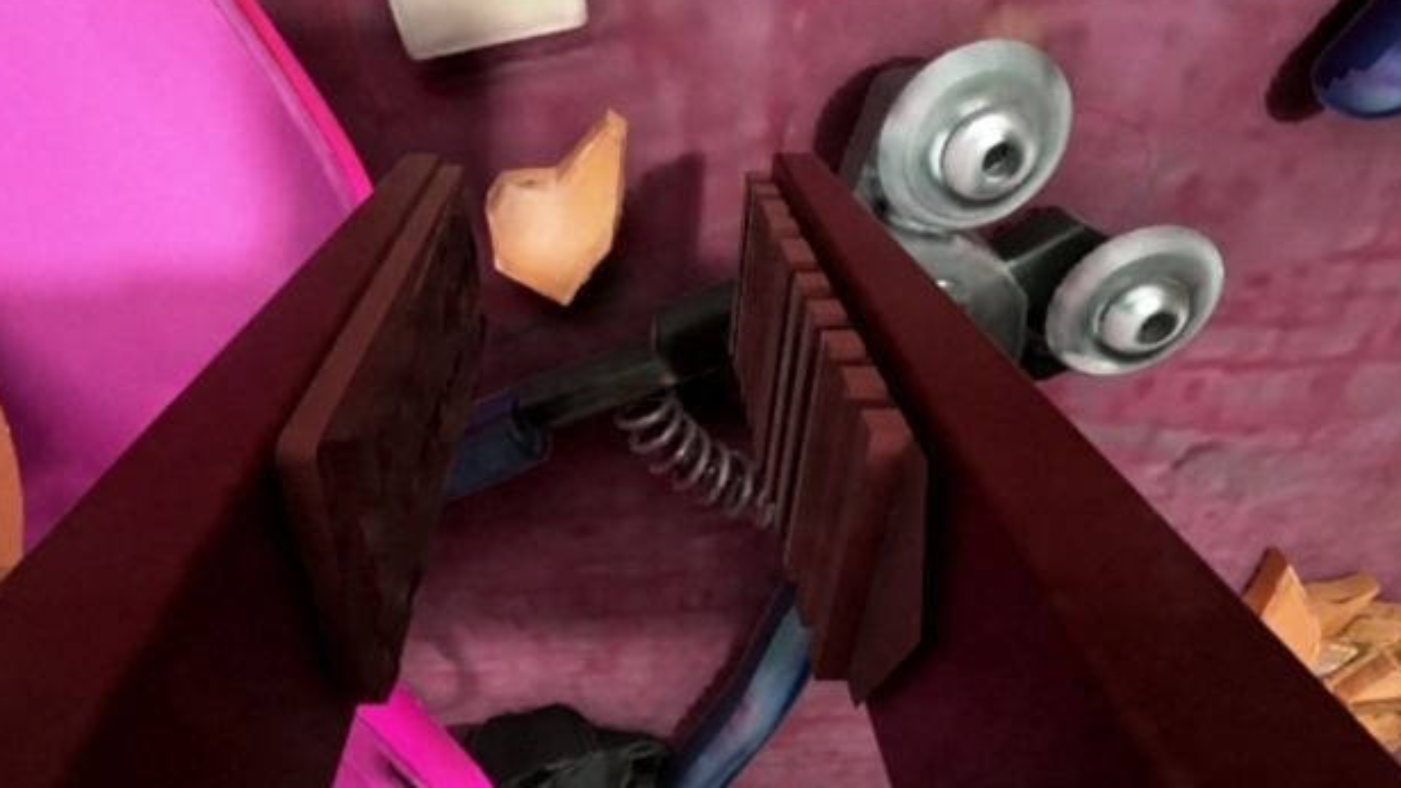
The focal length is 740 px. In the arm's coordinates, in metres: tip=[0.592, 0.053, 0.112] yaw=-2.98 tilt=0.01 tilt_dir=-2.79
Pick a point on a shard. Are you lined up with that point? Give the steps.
Shard: at (541, 251)
Spot straight below the gripper: (608, 176)
Offset right in the image ≈ -0.010 m
Offset up in the image ≈ -0.012 m
Image right, in the arm's axes = (cos(yaw), sin(yaw)) = (cos(-2.98), sin(-2.98)) = (-0.987, -0.161)
Image up, in the arm's axes = (-sin(yaw), cos(yaw)) = (0.161, -0.987)
Move = offset right × image right + offset up × image up = -0.010 × (-0.987, -0.161) + (-0.012) × (0.161, -0.987) = (0.008, 0.013) m
Goal = tip + move = (0.592, 0.053) + (0.008, 0.013) = (0.600, 0.066) m
Length of the move = √(0.008² + 0.013²) = 0.015 m
Lined up (within 0.02 m)? 0.015 < 0.02, so yes
